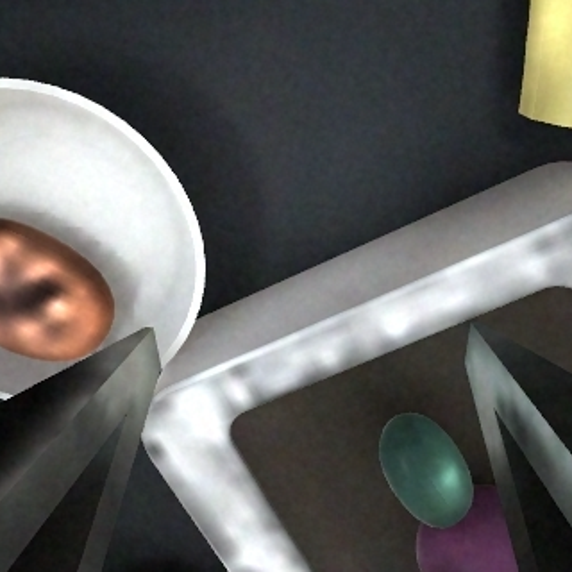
how far ahead along the gripper direction is the brown food at (22, 277)
approximately 74mm
which way to nudge the arm for the brown food at (22, 277), left or right
left
How far is the spot at pixel (29, 92) from my fingertips?
approximately 115mm
Horizontally speaking, is the spot at pixel (370, 481) right of the tool tip? Write 1 for yes and 0 for no.
1
Distance from the jaw tips to the spot at pixel (370, 481) along the approach axis?
approximately 37mm
